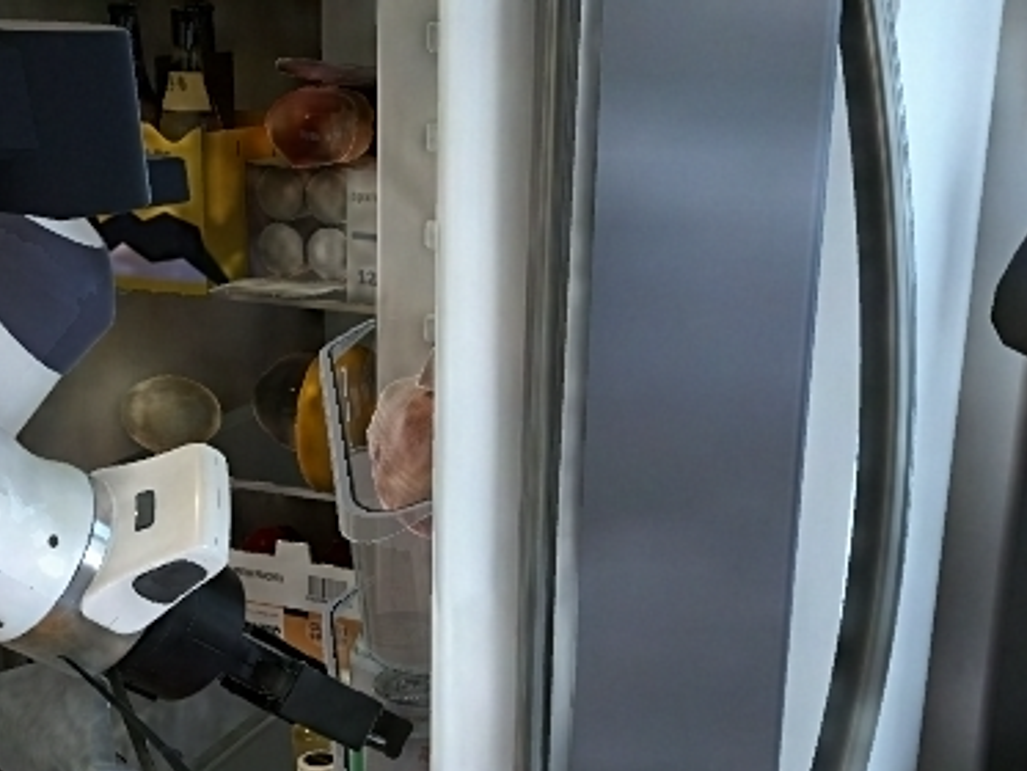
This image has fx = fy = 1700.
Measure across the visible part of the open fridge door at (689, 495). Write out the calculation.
True size ≈ 26.2 cm
Edge pixels: (336, 495), (910, 495)
Size in pixels = 910 - 336 = 574 px
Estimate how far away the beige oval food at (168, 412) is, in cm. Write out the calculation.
True size ≈ 8.7 cm
Edge pixels: (124, 424), (216, 400)
Size in pixels = √((216 - 124)² + (424 - 400)²) = 95 px
Distance = focal length · true size / size in pixels = 1700 · 8.7 / 95 = 155.7 cm
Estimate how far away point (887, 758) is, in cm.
153.1
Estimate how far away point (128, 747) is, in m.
1.664
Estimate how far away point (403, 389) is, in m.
1.063
